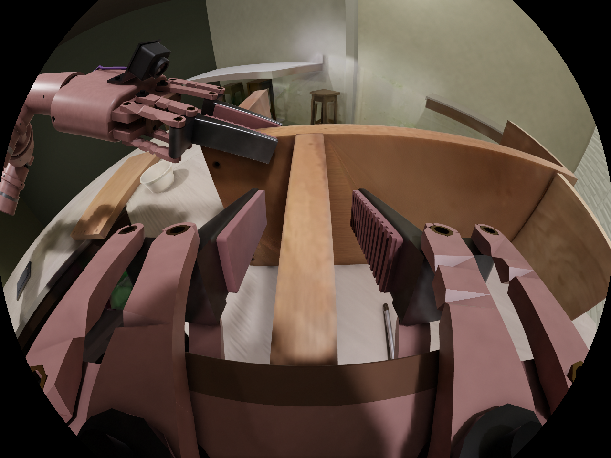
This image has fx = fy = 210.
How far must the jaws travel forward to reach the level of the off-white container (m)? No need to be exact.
0.29m.
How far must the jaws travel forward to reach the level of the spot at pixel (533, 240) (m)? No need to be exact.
0.06m.
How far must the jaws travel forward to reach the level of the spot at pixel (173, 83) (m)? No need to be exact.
0.06m.
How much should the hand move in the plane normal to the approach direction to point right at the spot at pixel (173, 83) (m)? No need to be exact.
0.12m to the left, 0.10m up.
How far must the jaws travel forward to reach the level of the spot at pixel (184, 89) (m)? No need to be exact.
0.05m.
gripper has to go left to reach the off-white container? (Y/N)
Y.
